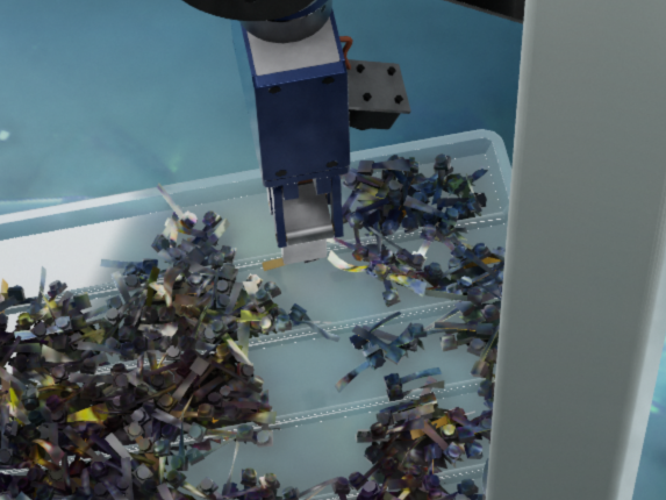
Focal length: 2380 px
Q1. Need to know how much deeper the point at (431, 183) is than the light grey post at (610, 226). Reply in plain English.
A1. 572 mm behind.

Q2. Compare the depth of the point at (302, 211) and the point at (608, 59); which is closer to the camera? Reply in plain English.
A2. I'd say the point at (608, 59).

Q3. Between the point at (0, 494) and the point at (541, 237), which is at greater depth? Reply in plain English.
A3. That would be the point at (0, 494).

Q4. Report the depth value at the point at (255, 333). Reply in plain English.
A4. That's 1184 mm.

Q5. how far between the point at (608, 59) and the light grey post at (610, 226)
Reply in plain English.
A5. About 76 mm apart.

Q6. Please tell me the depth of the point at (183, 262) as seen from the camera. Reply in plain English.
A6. 1196 mm, roughly.

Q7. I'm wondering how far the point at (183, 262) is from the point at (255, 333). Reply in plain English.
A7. They're about 52 mm apart.

